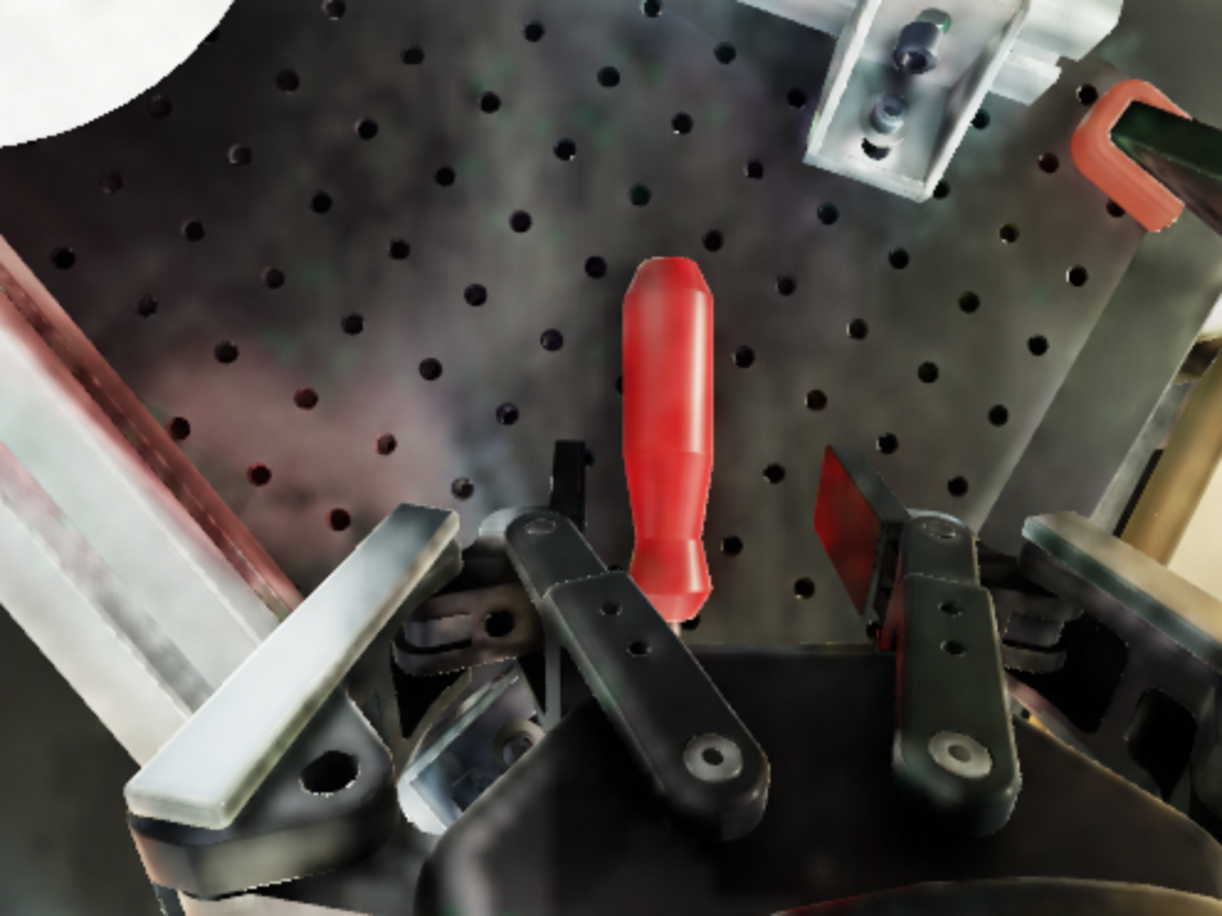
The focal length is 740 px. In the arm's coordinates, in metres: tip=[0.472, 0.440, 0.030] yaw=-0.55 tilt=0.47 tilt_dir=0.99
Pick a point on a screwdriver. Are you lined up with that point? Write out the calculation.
Screwdriver: pixel (687, 403)
Where the gripper would land: (687, 478)
Offset right in the picture ≈ 0.000 m
Offset up in the picture ≈ 0.020 m
Picture right, in the arm's axes = (cos(yaw), sin(yaw)) = (cos(-0.55), sin(-0.55)) = (0.853, -0.523)
Picture up, in the arm's axes = (-sin(yaw), cos(yaw)) = (0.523, 0.853)
Move = offset right × picture right + offset up × picture up = 0.000 × (0.853, -0.523) + 0.020 × (0.523, 0.853) = (0.010, 0.017) m
Target = tip + move = (0.472, 0.440) + (0.010, 0.017) = (0.482, 0.457) m
Length of the move = √(0.010² + 0.017²) = 0.01972 m
Lined up (within 0.02 m)? 0.01972 < 0.02, so yes
